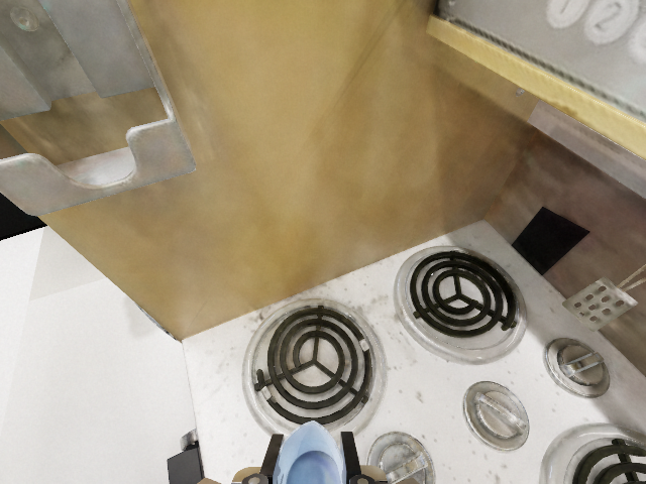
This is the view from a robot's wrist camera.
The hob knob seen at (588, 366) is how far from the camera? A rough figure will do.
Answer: Estimated at 27 centimetres.
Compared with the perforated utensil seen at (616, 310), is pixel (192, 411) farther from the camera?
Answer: Yes
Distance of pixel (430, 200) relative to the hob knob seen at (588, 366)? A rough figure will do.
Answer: Approximately 20 centimetres.
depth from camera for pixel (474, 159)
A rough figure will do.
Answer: Around 29 centimetres.
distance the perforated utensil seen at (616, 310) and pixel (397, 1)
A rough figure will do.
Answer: That's roughly 26 centimetres.
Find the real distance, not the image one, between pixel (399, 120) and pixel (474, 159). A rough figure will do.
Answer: Approximately 12 centimetres.
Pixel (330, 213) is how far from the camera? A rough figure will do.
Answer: Maybe 26 centimetres.
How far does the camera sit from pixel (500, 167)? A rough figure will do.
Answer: Maybe 32 centimetres.
